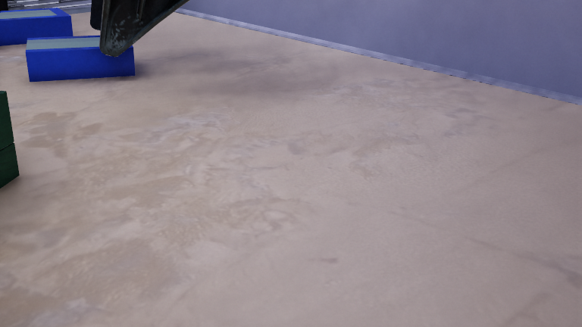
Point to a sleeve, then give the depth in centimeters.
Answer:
(67, 66), 44.4 centimeters

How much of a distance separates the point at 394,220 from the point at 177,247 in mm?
93

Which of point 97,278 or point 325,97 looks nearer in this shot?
point 97,278

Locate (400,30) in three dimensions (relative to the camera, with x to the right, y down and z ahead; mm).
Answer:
(104, -126, 593)

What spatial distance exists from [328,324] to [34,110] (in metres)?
0.265

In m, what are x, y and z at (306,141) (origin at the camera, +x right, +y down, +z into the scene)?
(0.009, -0.013, 0.353)

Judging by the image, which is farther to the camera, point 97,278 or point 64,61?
point 64,61

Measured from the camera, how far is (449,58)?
566 millimetres

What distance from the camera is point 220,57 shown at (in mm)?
525

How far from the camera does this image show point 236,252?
24.2 cm

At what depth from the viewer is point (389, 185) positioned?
30.2 centimetres

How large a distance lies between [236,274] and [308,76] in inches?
10.76

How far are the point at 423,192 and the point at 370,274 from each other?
0.078 m

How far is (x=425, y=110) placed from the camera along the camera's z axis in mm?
412

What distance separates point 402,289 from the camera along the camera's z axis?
223 millimetres

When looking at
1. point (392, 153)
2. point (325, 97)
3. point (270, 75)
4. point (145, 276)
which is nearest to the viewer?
point (145, 276)

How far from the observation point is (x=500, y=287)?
226 mm

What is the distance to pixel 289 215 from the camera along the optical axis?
0.271 metres
